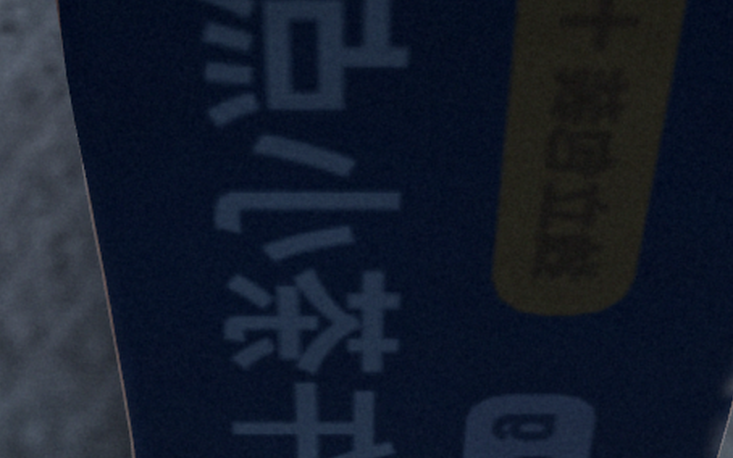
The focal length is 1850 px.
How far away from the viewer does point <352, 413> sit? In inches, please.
It's about 5.6 inches away.
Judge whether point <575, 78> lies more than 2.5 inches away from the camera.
Yes.
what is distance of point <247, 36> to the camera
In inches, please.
Close to 4.4 inches.
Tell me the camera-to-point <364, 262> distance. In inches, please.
Looks like 5.1 inches.
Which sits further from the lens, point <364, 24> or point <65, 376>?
Point <65, 376> is further.
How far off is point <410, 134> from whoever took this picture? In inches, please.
It's about 4.7 inches away.
